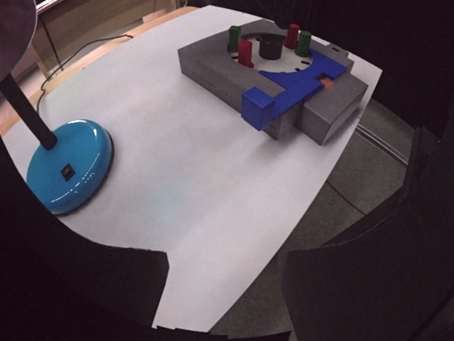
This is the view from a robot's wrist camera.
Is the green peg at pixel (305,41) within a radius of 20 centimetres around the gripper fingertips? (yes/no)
no

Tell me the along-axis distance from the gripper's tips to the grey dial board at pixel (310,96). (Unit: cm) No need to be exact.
around 16 centimetres

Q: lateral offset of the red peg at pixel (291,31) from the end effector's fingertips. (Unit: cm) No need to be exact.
10 centimetres to the right

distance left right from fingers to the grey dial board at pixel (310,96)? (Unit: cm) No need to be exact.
10 centimetres to the right

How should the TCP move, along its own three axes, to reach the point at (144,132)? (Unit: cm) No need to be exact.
10 centimetres to the left / 3 centimetres up / 18 centimetres forward

